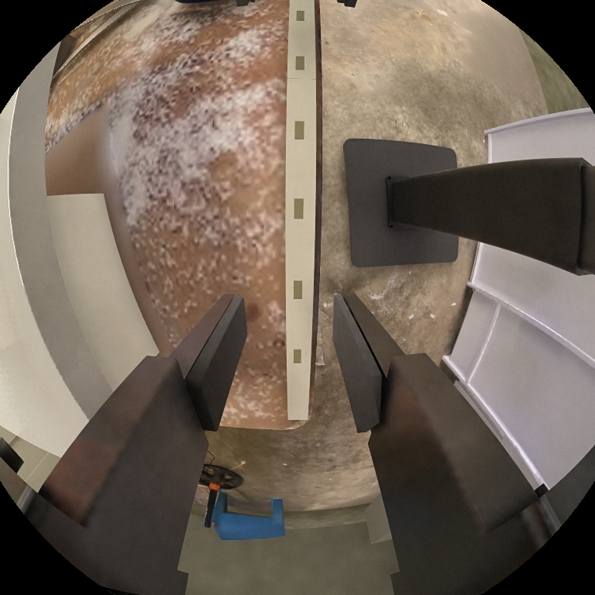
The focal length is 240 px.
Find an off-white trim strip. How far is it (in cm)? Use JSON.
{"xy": [300, 115], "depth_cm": 8.4}
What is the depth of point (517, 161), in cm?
22.3
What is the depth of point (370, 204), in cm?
79.5
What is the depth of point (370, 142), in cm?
71.2
